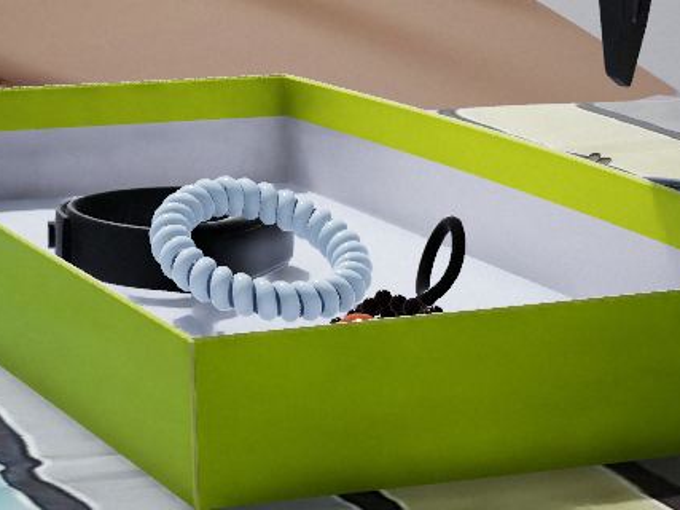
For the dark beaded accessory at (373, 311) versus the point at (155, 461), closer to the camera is the point at (155, 461).
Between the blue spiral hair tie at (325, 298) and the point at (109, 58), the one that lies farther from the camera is the point at (109, 58).
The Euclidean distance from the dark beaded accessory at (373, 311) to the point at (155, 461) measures 9 centimetres.
